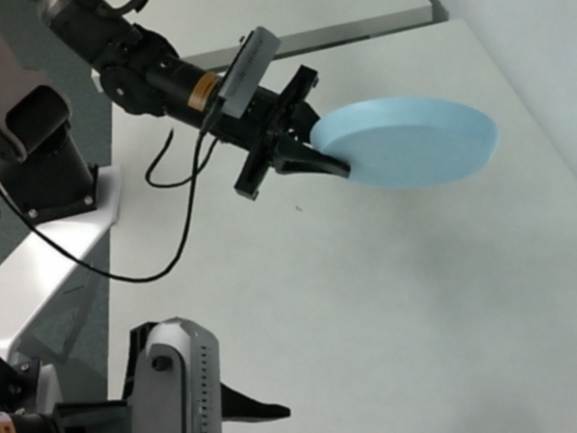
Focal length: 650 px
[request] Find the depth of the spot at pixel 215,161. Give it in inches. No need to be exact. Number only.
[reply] 37
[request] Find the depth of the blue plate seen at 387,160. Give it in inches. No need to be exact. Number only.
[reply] 24
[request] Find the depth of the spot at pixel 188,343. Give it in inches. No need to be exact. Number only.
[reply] 11
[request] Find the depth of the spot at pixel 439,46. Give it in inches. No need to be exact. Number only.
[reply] 41
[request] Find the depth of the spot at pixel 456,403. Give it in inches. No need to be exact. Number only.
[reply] 25
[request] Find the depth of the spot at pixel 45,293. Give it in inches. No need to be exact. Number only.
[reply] 35
